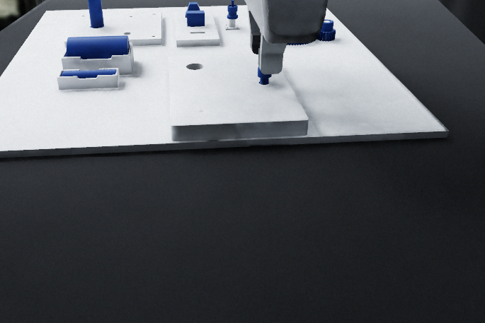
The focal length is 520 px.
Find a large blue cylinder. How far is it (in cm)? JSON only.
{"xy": [108, 46], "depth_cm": 50.7}
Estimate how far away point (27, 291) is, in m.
0.275
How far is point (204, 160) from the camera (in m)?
0.389
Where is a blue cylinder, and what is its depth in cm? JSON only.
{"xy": [95, 6], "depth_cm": 60.9}
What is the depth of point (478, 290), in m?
0.275
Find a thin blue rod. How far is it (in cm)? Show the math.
Pixel: (88, 72)
Edges: (62, 75), (116, 73)
Size in the image = √((116 - 62)² + (75 - 73)²) = 54 px
True size ≈ 4.9 cm
Distance = focal length · true size / size in the image = 520 · 4.9 / 54 = 47.2 cm
